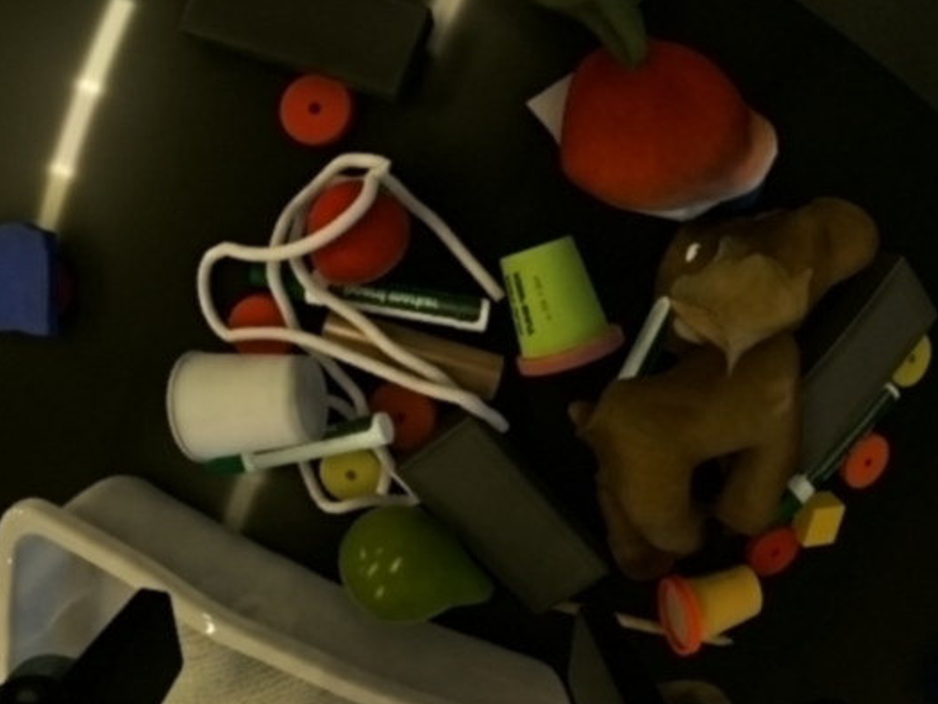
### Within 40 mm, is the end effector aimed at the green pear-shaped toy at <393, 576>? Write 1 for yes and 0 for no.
0

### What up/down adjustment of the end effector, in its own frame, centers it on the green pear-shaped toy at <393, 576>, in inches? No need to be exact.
Move the gripper 3 in down.

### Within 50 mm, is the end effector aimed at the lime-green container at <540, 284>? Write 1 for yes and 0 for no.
0

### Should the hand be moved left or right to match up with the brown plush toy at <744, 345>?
For the brown plush toy at <744, 345>, it's right.

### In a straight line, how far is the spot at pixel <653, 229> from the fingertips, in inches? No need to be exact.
Looks like 9 in.

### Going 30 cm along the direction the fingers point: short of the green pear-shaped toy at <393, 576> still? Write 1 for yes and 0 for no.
0

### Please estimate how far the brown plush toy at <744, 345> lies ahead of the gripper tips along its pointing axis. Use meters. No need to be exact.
0.11 m in the pointing direction.

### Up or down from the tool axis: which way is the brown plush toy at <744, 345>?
It's up in the gripper's frame.

